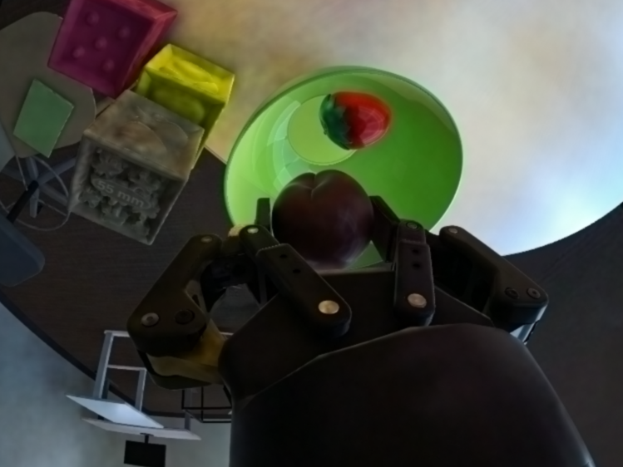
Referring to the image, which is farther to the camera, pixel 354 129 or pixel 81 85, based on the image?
pixel 81 85

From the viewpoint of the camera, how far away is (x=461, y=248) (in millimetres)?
122

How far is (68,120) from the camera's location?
72.6 cm

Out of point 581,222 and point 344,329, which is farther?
point 581,222

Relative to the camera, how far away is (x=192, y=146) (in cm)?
15.6

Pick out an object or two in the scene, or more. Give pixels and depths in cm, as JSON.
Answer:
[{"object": "green rectangular slab", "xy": [35, 121], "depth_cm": 67.7}, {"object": "grey block", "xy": [122, 143], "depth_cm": 12.3}, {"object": "red strawberry", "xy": [350, 120], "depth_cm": 19.6}, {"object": "swivel chair", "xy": [4, 258], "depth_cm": 82.4}, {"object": "yellow-green block", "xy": [184, 95], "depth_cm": 15.9}, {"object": "magenta block", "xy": [97, 42], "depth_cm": 12.2}]

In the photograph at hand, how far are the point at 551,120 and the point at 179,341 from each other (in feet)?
1.23

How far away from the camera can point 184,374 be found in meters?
0.08

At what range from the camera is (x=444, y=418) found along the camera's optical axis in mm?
32

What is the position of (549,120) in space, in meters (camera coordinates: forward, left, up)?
(0.255, -0.257, 0.120)

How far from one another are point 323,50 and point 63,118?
0.94 m

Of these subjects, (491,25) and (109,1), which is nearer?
(109,1)

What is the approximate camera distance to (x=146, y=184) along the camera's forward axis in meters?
0.13

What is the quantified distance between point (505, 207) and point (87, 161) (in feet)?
1.35

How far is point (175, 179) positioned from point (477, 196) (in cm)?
31.3

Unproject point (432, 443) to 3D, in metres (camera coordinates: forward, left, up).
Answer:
(0.030, -0.015, -0.024)

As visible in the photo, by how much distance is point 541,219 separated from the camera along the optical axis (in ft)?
1.21

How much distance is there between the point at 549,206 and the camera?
0.35 meters
